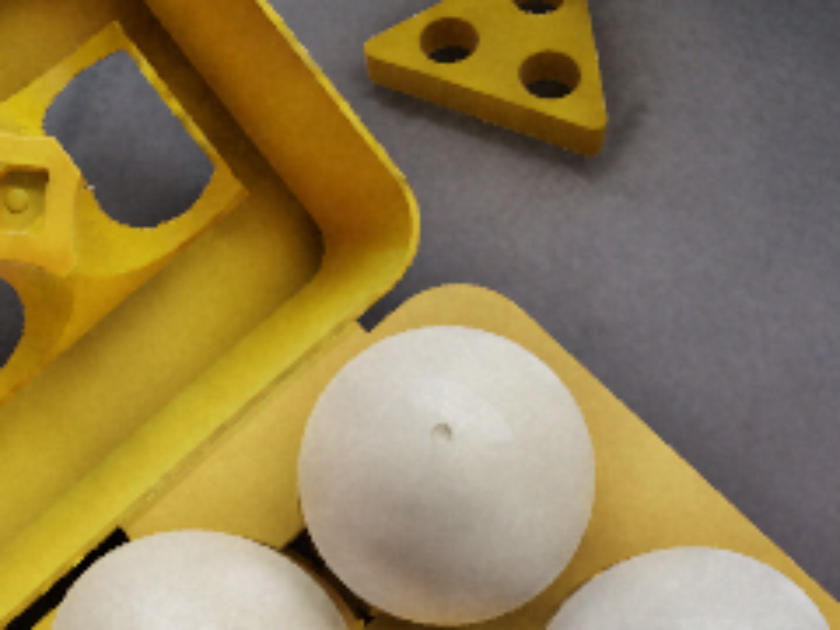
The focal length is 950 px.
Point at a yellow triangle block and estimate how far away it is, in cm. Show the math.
Location: (481, 12)
Edge pixels: (382, 84), (594, 47)
Apparent size = √((594 − 382)² + (84 − 47)²) = 215 px
Physical size ≈ 4.4 cm
Depth = focal length × physical size ÷ apparent size = 950 × 4.4 ÷ 215 = 19.4 cm
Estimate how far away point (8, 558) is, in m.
0.143
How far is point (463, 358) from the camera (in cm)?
11.0
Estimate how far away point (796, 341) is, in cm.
16.9
